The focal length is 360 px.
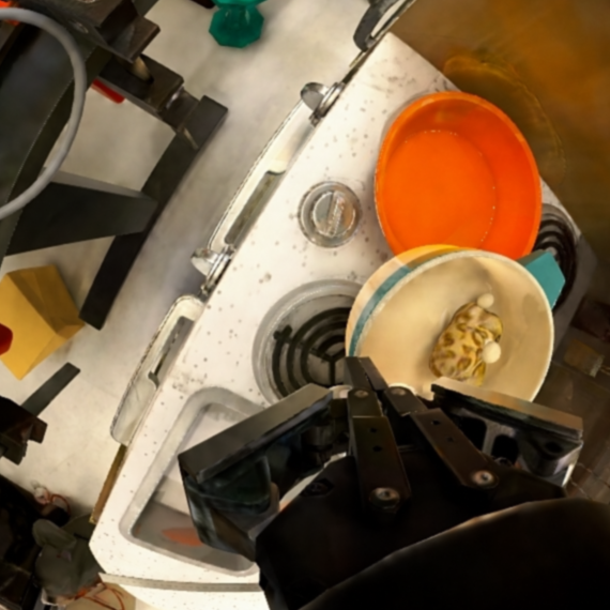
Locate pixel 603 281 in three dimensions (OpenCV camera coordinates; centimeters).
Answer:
(38.3, -2.9, 34.3)

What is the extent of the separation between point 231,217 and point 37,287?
1.821 ft

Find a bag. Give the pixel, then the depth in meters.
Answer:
(81,563), 0.728 meters

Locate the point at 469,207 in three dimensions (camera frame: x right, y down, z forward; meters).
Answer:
(0.144, -0.085, 0.280)

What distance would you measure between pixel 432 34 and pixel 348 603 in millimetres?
339

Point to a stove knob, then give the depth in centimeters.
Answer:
[330, 210], 26.5 centimeters

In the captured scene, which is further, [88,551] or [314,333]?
[88,551]

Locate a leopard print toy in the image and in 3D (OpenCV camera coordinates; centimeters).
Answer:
[484, 326], at (10.9, 1.3, 19.7)

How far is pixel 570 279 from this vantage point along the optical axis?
33.1cm

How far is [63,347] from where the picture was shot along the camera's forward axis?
0.788m

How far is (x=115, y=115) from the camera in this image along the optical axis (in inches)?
26.94

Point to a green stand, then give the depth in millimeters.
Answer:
[242, 19], 629 millimeters

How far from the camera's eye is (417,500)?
7.3 cm

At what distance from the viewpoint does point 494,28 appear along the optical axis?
0.175 meters

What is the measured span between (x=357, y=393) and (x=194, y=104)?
17.8 cm

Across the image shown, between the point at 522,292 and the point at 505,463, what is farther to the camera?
the point at 522,292

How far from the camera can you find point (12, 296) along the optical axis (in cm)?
57.2

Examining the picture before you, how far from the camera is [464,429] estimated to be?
0.113 meters

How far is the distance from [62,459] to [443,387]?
1.185m

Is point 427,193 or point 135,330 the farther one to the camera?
point 135,330

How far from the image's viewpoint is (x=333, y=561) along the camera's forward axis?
57 mm
